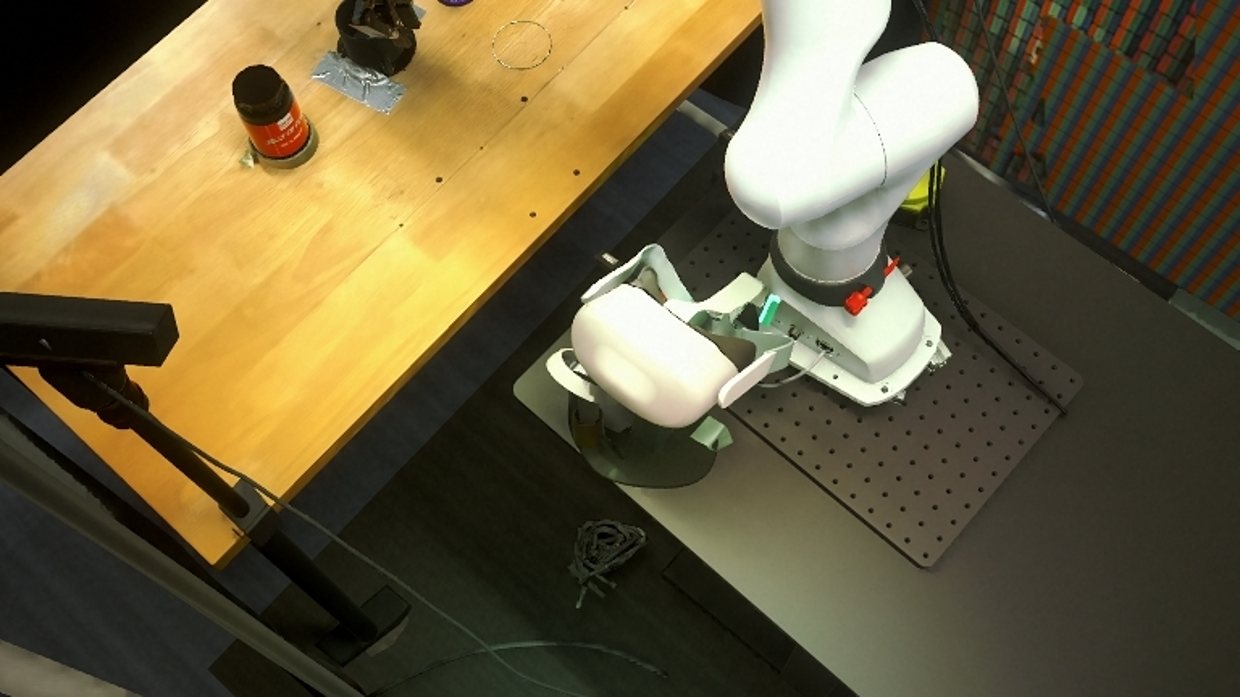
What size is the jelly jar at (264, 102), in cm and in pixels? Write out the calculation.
True size: about 12.5 cm
Edges: (247, 67), (292, 157)
Size in pixels = sqrt((292 - 247)^2 + (157 - 67)^2) = 101 px
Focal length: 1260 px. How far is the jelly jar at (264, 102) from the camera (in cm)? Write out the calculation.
Depth = focal length * true size / size in pixels = 1260 * 12.5 / 101 = 155.9 cm
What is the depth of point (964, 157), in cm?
258.8
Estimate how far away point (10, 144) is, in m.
1.969
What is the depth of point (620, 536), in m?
2.224
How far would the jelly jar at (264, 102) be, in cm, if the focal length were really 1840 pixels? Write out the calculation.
Depth = focal length * true size / size in pixels = 1840 * 12.5 / 101 = 227.7 cm
